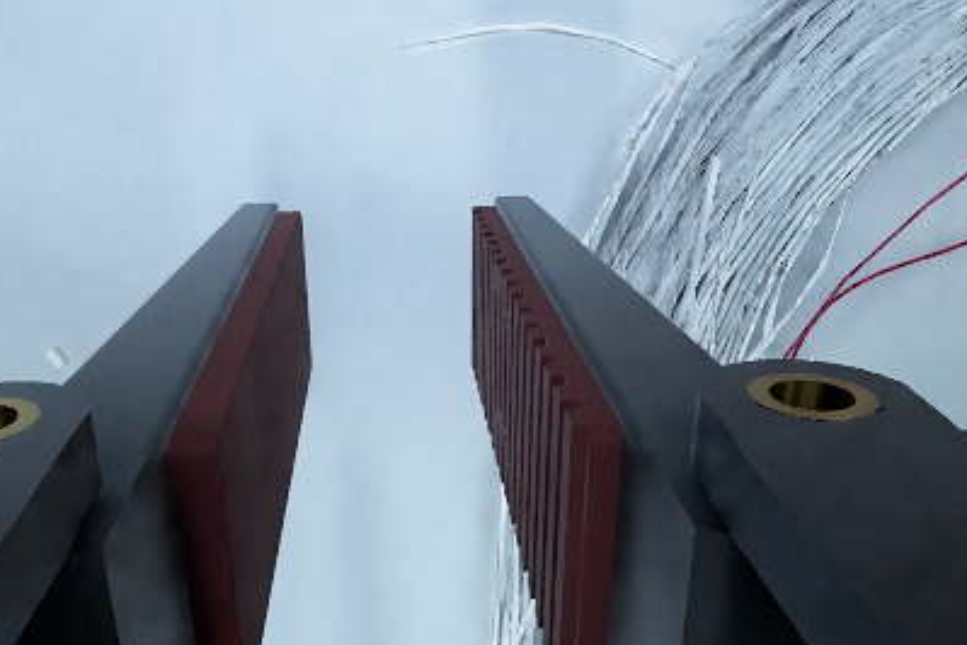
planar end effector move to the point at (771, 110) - 8.0 centimetres right; 1.4 centimetres up.
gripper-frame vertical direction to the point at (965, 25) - Up.
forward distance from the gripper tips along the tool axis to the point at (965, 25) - 9.6 centimetres.
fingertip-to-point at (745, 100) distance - 11.8 centimetres.
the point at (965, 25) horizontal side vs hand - Right.
